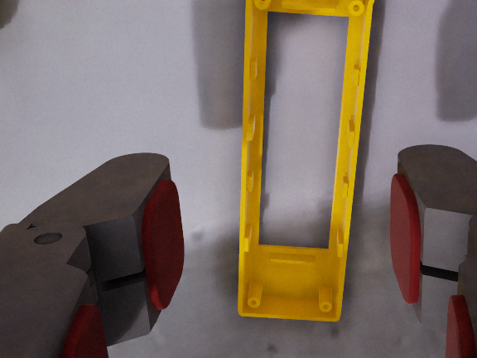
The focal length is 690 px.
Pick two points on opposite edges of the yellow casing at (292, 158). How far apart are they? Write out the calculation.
Physical size ≈ 4.0 cm
Edges: (241, 157), (356, 160)
Apparent size = √((356 − 241)² + (160 − 157)²) = 115 px
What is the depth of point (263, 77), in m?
0.240
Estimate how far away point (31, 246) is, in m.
0.149
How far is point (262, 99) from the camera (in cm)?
24.4
